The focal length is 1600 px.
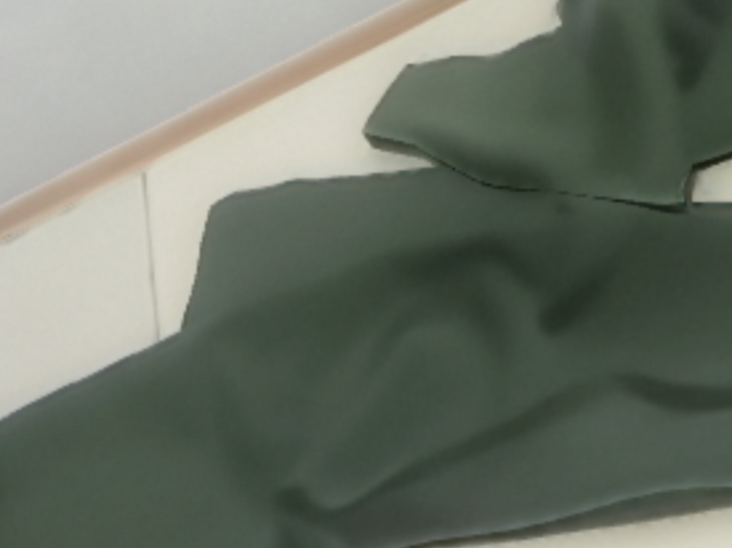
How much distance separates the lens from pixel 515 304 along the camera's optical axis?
36.9cm

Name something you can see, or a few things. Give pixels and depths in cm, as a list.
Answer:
- rumpled green fabric strip (389, 349): 38.3 cm

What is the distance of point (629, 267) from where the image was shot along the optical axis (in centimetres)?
35.5

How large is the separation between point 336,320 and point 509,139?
0.063m

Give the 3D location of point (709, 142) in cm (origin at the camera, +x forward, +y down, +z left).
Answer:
(38.3, -3.2, -8.3)

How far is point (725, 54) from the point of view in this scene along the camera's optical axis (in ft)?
1.294

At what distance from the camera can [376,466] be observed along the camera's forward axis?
1.171ft

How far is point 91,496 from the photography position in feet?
1.325

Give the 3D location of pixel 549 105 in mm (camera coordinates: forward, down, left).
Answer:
(411, -44, -47)

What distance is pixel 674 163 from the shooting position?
381mm

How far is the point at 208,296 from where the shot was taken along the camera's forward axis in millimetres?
434

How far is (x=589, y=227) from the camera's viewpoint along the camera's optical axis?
0.372m
